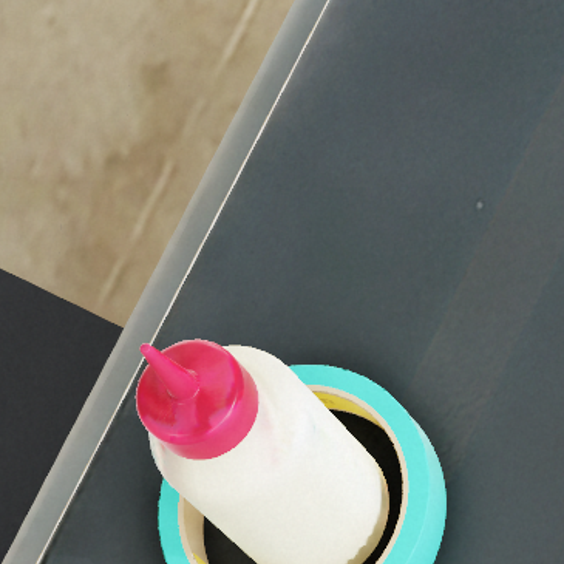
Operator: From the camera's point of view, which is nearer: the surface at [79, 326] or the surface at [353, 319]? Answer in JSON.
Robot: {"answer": "surface at [353, 319]"}
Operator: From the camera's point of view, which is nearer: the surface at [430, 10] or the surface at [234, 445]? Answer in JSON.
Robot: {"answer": "surface at [234, 445]"}
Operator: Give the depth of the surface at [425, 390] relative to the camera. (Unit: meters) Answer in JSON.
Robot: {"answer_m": 1.19}
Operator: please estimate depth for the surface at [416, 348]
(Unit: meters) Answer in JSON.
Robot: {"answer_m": 1.19}
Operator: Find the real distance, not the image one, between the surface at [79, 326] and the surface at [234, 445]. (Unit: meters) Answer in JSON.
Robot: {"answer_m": 0.98}
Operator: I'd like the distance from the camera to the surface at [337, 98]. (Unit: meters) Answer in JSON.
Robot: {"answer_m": 1.24}
